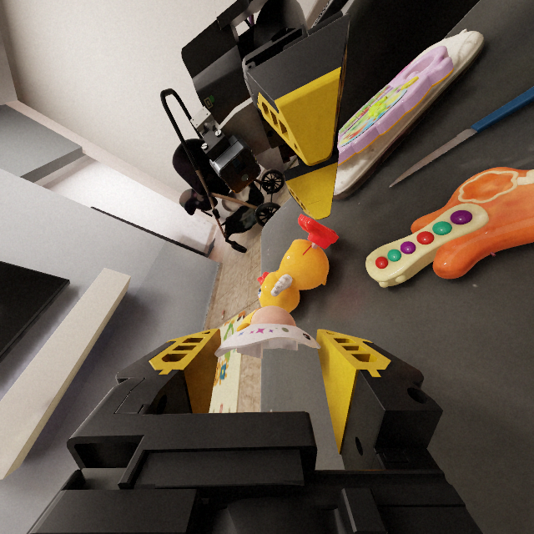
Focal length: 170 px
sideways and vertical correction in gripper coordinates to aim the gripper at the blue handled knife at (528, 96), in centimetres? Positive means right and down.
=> 27.4, -21.1
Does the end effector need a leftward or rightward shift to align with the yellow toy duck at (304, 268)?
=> right
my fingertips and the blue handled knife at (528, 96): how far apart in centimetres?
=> 36.4
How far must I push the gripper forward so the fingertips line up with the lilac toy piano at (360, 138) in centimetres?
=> 21.6
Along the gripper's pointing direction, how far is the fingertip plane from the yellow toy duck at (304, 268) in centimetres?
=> 13.8
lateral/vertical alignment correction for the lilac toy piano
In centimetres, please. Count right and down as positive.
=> 15.0, -20.8
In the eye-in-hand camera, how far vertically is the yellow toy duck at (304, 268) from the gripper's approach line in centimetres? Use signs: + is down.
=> -1.3
